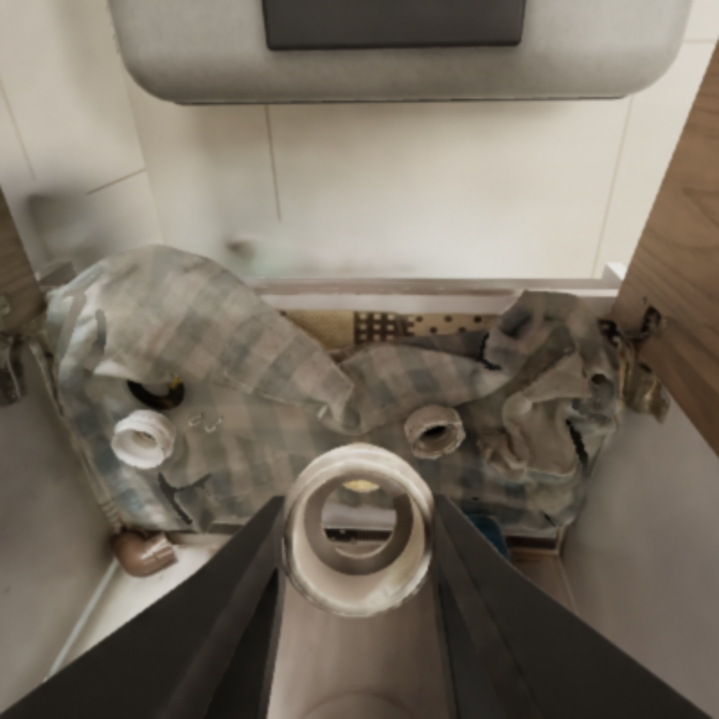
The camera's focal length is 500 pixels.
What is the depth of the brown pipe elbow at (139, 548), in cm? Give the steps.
Real size ≈ 5.6 cm
Edges: (130, 528), (153, 575)
Size in pixels = √((153 - 130)² + (575 - 528)²) = 52 px
Depth = focal length × real size / size in pixels = 500 × 5.6 / 52 = 53.8 cm
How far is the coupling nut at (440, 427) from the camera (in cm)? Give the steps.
Real size ≈ 4.6 cm
Edges: (408, 441), (459, 420)
Size in pixels = √((459 - 408)² + (441 - 420)²) = 55 px
Depth = focal length × real size / size in pixels = 500 × 4.6 / 55 = 41.8 cm
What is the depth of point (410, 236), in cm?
67.2
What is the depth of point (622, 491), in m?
0.39
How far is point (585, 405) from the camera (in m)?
0.41
